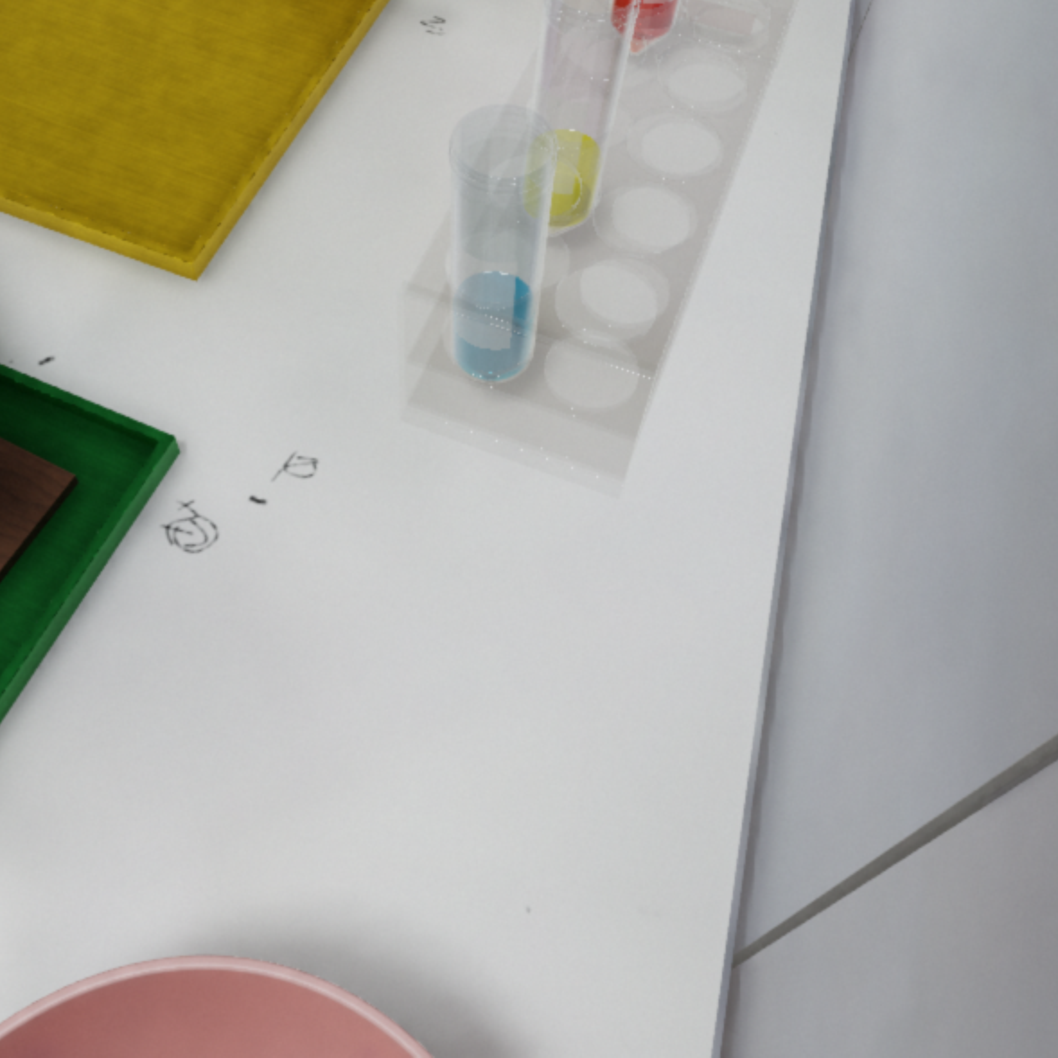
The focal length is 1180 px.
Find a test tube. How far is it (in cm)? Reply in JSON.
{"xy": [487, 229], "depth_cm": 33.5}
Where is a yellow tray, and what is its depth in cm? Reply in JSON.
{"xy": [141, 144], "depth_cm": 48.6}
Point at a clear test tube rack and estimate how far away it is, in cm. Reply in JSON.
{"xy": [602, 360], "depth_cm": 34.4}
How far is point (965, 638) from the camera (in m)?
0.211
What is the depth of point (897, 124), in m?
0.396
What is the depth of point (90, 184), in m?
0.474
